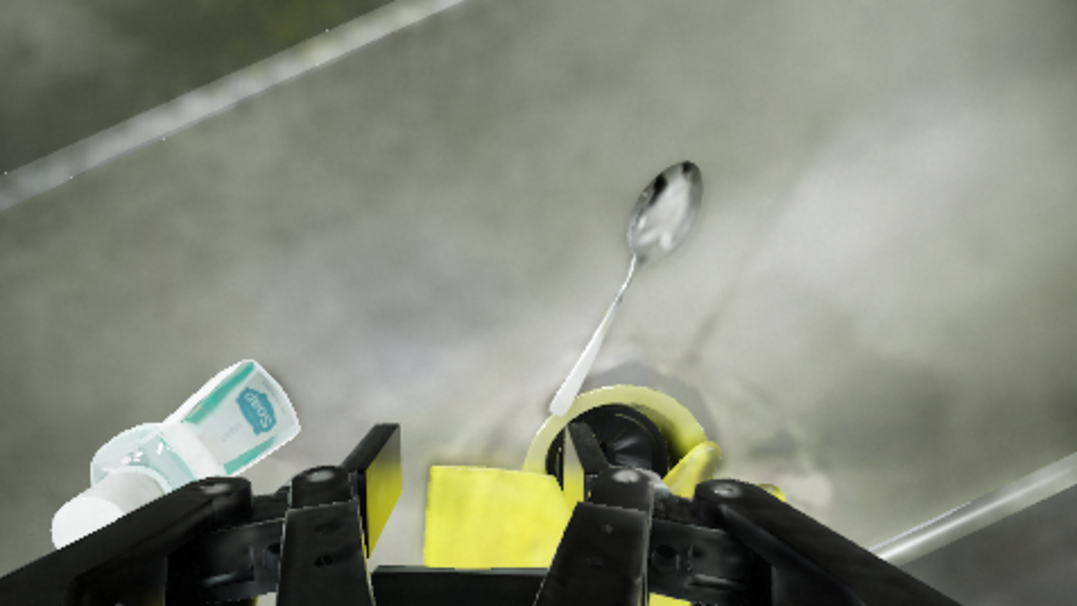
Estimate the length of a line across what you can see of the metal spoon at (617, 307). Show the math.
True size ≈ 15.3 cm
Edge pixels: (565, 413), (690, 162)
Size in the image = √((690 − 565)² + (413 − 162)²) = 280 px
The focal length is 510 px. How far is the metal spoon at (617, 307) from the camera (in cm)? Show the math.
Depth = focal length × true size / size in the image = 510 × 15.3 / 280 = 27.9 cm
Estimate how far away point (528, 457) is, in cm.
29.6
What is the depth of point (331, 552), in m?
0.07
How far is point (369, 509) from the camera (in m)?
0.12
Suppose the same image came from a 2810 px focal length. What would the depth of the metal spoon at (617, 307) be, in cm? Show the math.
Depth = focal length × true size / size in the image = 2810 × 15.3 / 280 = 153.5 cm
